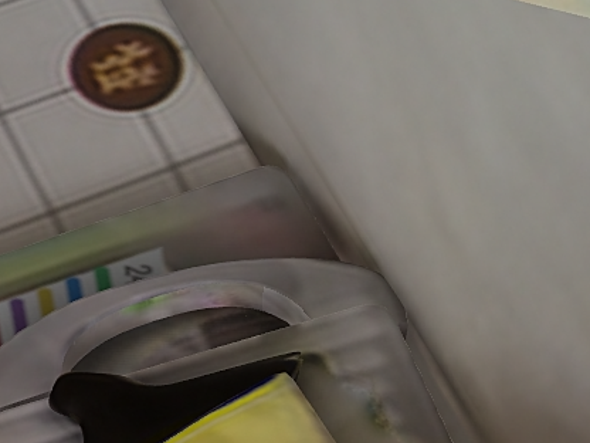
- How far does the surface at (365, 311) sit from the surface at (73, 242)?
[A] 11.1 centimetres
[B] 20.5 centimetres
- A
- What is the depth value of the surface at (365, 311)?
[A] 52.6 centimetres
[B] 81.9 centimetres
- B
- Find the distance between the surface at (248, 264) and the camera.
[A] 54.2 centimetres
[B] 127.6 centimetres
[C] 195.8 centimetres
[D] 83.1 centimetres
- D
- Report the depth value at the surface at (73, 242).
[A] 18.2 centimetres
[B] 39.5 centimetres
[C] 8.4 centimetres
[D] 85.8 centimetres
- D
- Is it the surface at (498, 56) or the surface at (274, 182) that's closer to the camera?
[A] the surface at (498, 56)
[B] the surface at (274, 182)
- A
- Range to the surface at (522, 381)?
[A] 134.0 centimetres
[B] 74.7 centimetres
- B
